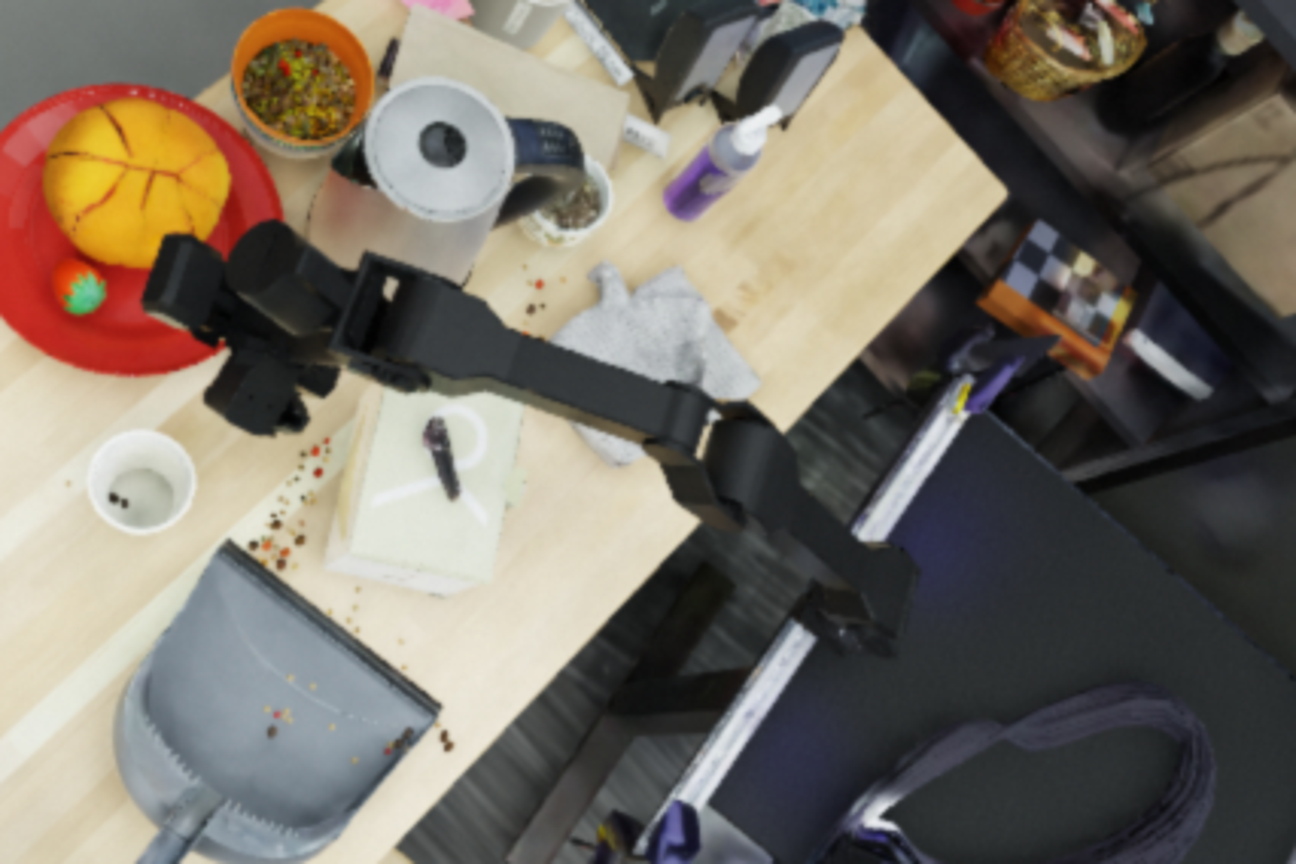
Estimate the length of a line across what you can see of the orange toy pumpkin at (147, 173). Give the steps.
Actual size: about 14.1 cm
Opposite edges: (55, 219), (212, 141)
Apparent size = sqrt((212 - 55)^2 + (219 - 141)^2) = 175 px
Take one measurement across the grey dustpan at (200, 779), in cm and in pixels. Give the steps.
Actual size: about 19.0 cm
Opposite edges: (112, 710), (306, 862)
Apparent size = sqrt((306 - 112)^2 + (862 - 710)^2) = 246 px
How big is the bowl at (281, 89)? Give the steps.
Actual size: about 12.0 cm
Opposite edges: (234, 77), (373, 77)
Apparent size = 373 - 234 = 139 px
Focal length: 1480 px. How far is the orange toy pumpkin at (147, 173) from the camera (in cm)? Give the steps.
Distance = focal length * actual size / apparent size = 1480 * 14.1 / 175 = 119.2 cm
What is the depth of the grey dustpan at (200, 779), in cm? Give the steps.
Distance = focal length * actual size / apparent size = 1480 * 19.0 / 246 = 114.3 cm
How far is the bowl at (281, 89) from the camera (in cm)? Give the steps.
Distance = focal length * actual size / apparent size = 1480 * 12.0 / 139 = 127.8 cm
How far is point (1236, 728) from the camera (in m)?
1.545
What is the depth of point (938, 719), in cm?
144.8
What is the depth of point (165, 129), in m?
1.209
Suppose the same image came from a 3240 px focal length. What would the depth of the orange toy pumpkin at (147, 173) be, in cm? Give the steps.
Distance = focal length * actual size / apparent size = 3240 * 14.1 / 175 = 261.1 cm
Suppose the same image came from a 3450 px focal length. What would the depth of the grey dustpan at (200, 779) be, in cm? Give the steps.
Distance = focal length * actual size / apparent size = 3450 * 19.0 / 246 = 266.5 cm
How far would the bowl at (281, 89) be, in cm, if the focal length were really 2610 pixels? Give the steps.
Distance = focal length * actual size / apparent size = 2610 * 12.0 / 139 = 225.3 cm
